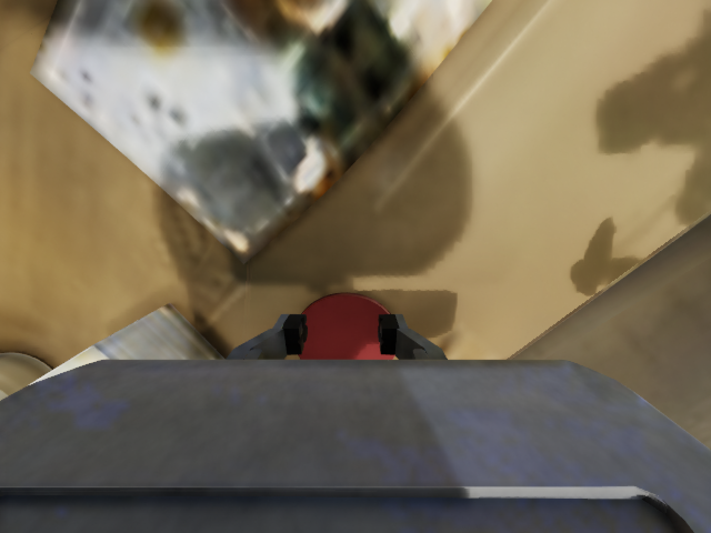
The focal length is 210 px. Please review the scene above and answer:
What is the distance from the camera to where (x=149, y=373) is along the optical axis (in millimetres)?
71

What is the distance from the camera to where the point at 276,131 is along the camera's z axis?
0.126 m

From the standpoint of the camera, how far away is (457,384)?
0.223 ft

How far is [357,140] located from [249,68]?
7.0cm

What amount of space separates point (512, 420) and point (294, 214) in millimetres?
144

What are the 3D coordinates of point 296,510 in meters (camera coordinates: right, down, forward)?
(-0.012, 0.051, 0.043)

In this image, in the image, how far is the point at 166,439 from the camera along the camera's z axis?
0.053 m

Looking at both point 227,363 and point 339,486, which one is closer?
point 339,486

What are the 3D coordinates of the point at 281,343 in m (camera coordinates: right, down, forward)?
(-0.040, 0.042, 0.112)

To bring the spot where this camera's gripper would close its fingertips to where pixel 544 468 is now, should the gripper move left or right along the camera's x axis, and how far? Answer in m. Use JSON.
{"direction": "right", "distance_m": 0.052}

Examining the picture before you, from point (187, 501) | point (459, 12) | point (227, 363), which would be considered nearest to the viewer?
point (187, 501)

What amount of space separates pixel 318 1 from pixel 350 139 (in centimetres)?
6.4

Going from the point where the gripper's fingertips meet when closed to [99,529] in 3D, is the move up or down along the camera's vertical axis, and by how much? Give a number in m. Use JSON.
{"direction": "down", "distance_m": 0.016}

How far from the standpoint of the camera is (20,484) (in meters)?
0.045

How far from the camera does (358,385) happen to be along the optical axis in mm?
67

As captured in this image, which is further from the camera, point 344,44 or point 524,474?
point 344,44

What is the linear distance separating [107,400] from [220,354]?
0.437 feet

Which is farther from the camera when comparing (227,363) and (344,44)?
(344,44)

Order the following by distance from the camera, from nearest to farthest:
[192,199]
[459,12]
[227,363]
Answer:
1. [227,363]
2. [459,12]
3. [192,199]

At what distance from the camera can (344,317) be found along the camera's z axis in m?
0.166

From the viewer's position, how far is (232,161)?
0.431ft

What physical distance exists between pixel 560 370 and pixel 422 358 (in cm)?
4.7

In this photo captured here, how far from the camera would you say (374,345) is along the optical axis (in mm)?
175

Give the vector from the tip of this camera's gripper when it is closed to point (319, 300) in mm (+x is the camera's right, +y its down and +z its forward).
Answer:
(-20, -9, 30)

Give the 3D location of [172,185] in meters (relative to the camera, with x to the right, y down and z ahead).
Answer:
(-0.121, -0.053, 0.137)

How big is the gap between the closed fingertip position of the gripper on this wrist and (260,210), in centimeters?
9.4

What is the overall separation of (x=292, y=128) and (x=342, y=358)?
0.572ft
